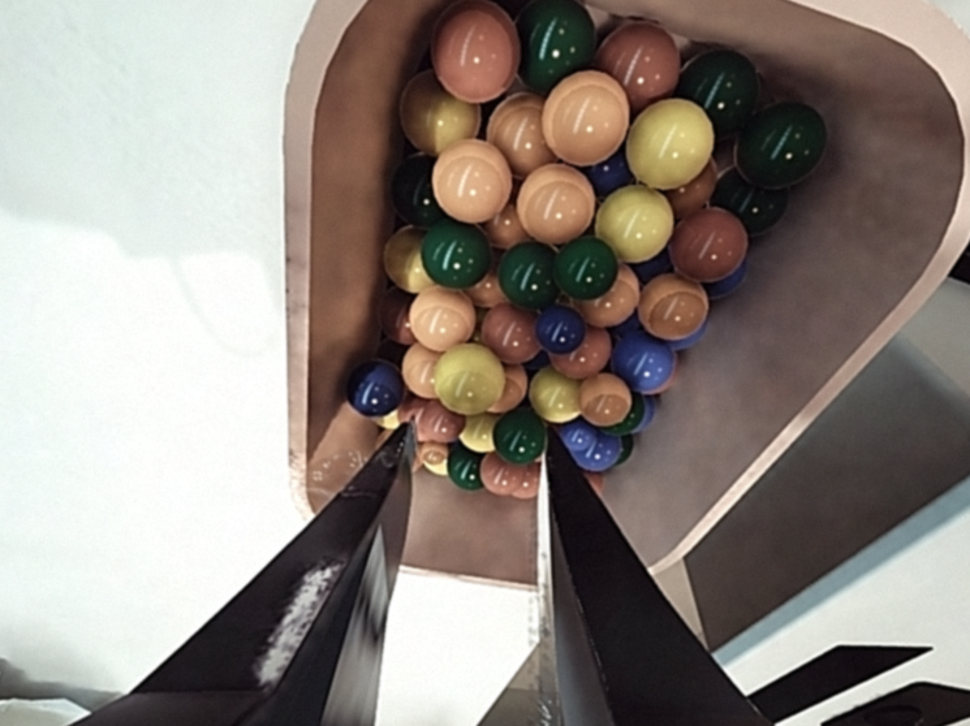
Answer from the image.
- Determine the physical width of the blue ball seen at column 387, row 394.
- I'd put it at 1.6 cm.
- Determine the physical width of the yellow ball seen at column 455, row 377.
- I'd put it at 1.8 cm.
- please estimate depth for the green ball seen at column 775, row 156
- 9.9 cm or so.
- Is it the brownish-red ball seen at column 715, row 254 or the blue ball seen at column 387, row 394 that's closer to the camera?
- The brownish-red ball, it seems.
